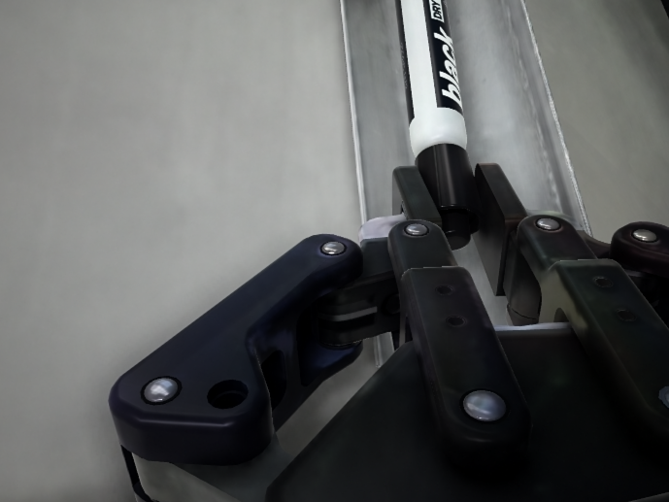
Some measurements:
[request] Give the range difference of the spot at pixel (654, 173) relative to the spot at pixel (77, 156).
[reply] approximately 0.462 metres
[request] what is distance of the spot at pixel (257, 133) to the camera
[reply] approximately 0.169 metres
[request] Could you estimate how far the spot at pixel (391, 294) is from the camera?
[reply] approximately 0.125 metres
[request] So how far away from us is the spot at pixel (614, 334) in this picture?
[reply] approximately 0.087 metres
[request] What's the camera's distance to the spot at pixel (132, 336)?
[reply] approximately 0.121 metres
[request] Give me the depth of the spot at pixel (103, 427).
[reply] approximately 0.111 metres
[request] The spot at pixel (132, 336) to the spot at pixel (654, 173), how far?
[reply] approximately 0.600 metres
